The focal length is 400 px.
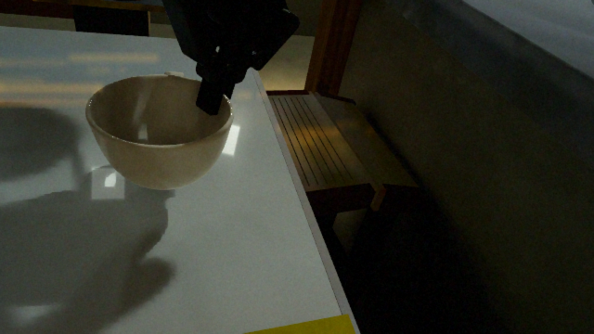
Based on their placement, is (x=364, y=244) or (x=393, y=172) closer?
(x=393, y=172)

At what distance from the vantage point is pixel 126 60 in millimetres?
562

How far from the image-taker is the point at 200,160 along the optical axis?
11.48 inches

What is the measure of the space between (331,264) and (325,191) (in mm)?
185

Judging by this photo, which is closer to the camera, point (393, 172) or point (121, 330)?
point (121, 330)

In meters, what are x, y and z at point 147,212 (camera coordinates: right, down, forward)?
(-0.132, 0.041, 0.353)

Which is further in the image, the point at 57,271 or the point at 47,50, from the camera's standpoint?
the point at 47,50

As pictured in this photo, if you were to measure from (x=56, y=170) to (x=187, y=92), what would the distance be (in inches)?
5.83

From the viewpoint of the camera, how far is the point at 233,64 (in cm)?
31.5

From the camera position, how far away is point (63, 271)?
0.968 ft

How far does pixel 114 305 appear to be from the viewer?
0.924 ft

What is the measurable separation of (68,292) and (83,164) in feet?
0.473

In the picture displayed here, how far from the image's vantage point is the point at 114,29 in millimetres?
773

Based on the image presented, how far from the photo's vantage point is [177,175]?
0.291m

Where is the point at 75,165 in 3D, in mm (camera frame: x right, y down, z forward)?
(-212, -1, 383)

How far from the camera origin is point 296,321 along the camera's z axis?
0.297 m

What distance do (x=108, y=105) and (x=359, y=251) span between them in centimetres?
47.2
